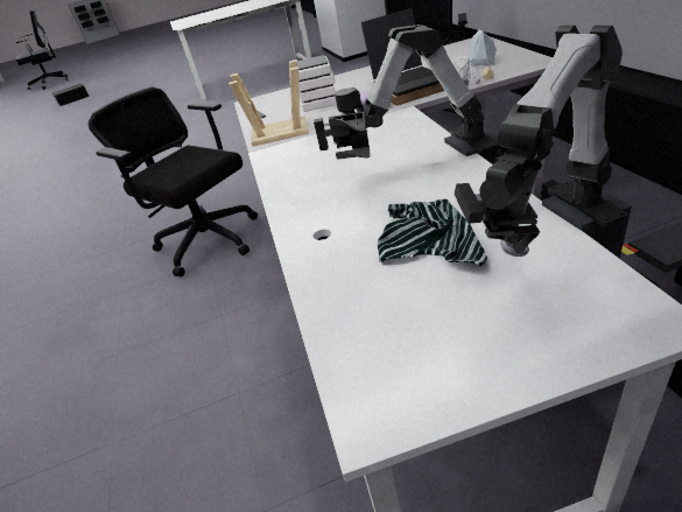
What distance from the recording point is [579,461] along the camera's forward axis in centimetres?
142.2

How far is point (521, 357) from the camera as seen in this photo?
86.0 centimetres

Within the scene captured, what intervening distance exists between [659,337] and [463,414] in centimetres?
38.6

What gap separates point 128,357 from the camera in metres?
2.143

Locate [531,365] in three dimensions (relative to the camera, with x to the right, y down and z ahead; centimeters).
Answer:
(34.0, 19.6, 84.2)

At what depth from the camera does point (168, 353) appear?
2.114 m

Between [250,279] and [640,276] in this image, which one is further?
[250,279]

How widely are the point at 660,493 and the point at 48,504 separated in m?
1.948

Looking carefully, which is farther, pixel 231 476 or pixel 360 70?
pixel 360 70

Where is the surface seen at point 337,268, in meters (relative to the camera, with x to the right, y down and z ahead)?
(-0.009, 0.032, 1.167)

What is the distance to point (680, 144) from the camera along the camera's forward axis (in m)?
2.275

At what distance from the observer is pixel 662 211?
229.0cm

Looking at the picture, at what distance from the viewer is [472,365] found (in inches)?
34.04

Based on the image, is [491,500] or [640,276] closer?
[640,276]

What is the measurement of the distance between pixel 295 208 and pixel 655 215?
1.853 m

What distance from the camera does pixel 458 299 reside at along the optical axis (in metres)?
1.008

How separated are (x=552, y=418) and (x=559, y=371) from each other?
85.7cm
